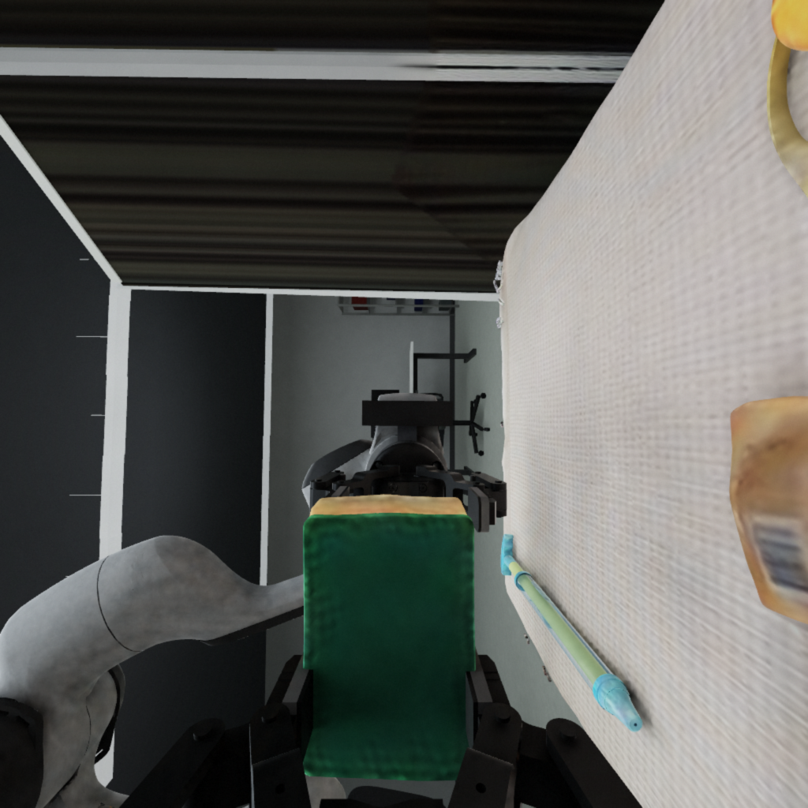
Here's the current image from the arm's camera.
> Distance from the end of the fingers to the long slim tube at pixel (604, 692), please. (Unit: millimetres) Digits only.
321
